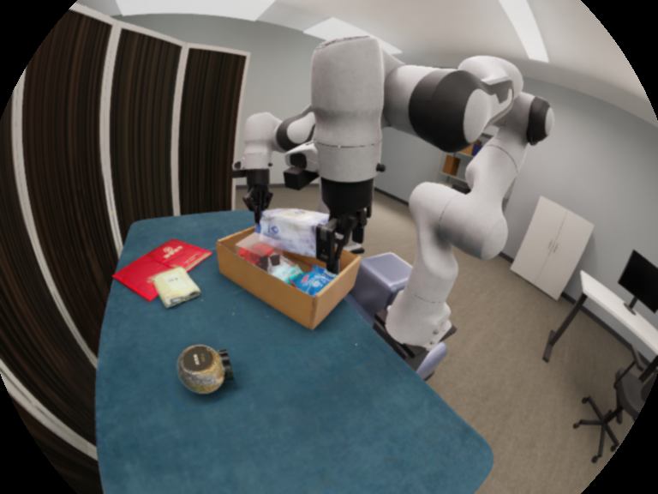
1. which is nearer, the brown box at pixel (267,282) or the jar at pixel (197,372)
jar
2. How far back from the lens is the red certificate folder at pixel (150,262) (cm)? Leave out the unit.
67.2
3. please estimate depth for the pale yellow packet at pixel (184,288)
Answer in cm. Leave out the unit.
57.9
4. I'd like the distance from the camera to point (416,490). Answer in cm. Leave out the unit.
25.0
